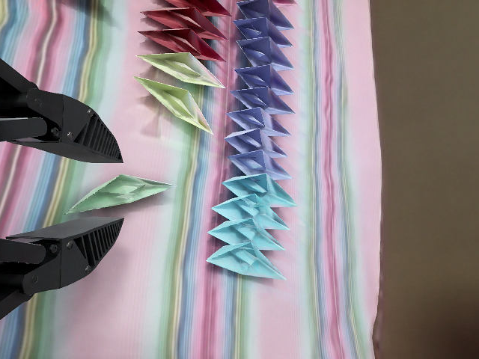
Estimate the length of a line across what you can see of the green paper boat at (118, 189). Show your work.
Actual size ≈ 2.3 cm
Opposite edges: (116, 176), (121, 204)
Apparent size = √((121 − 116)² + (204 − 176)²) = 28 px
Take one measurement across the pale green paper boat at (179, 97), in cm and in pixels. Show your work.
Actual size ≈ 2.6 cm
Opposite edges: (169, 109), (186, 89)
Apparent size = √((186 − 169)² + (109 − 89)²) = 26 px
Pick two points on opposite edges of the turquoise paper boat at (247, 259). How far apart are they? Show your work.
Actual size ≈ 3.1 cm
Opposite edges: (245, 275), (250, 242)
Apparent size = √((250 − 245)² + (275 − 242)²) = 33 px
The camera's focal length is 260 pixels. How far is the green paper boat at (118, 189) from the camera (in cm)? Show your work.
Depth = focal length × actual size / apparent size = 260 × 2.3 / 28 = 21.4 cm
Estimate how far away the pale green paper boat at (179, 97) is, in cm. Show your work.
Depth = focal length × actual size / apparent size = 260 × 2.6 / 26 = 26.0 cm
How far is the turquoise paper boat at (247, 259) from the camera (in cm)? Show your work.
Depth = focal length × actual size / apparent size = 260 × 3.1 / 33 = 24.4 cm
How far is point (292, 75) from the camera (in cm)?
34.2
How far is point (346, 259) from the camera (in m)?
0.33
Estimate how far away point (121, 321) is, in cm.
21.0
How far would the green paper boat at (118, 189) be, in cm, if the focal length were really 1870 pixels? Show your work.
Depth = focal length × actual size / apparent size = 1870 × 2.3 / 28 = 153.6 cm
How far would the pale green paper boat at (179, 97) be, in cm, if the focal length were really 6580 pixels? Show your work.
Depth = focal length × actual size / apparent size = 6580 × 2.6 / 26 = 658.0 cm
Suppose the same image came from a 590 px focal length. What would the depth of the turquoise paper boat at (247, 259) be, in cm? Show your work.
Depth = focal length × actual size / apparent size = 590 × 3.1 / 33 = 55.4 cm
